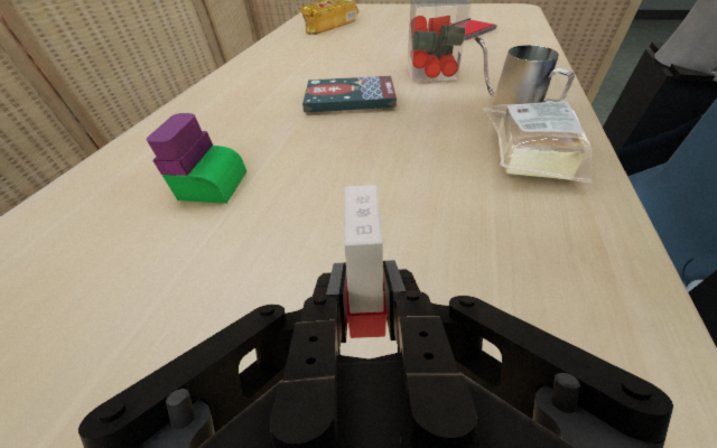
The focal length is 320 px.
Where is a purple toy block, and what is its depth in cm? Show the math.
Pixel: (180, 142)
Endpoints: (155, 165), (200, 126)
Span in pixels = sqrt((200 - 155)^2 + (165 - 126)^2) = 60 px
True span: about 6.5 cm
Distance from the camera = focal length * true span / span in pixels = 320 * 6.5 / 60 = 34.7 cm
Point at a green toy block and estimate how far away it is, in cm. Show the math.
Pixel: (221, 164)
Endpoints: (177, 199), (243, 161)
Span in pixels = sqrt((243 - 177)^2 + (199 - 161)^2) = 76 px
True span: about 8.7 cm
Distance from the camera = focal length * true span / span in pixels = 320 * 8.7 / 76 = 36.6 cm
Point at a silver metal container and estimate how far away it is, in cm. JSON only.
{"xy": [524, 66], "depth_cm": 41.4}
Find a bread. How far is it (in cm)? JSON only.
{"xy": [555, 138], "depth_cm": 33.6}
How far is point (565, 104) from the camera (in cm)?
37.4
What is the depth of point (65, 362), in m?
0.243
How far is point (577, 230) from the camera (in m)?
0.308
